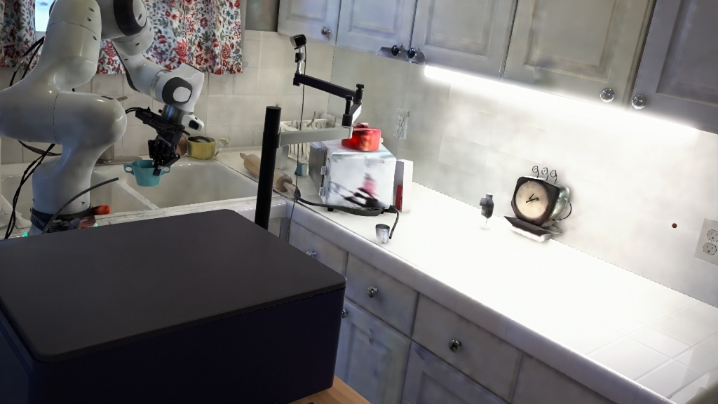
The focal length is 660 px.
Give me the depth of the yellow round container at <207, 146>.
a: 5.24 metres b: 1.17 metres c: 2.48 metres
c
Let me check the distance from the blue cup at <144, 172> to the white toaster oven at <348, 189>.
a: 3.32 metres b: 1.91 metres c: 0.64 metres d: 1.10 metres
c
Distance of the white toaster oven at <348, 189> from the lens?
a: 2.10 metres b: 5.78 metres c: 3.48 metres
a
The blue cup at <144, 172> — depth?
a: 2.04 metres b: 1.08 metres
a
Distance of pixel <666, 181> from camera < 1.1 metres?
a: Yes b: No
b
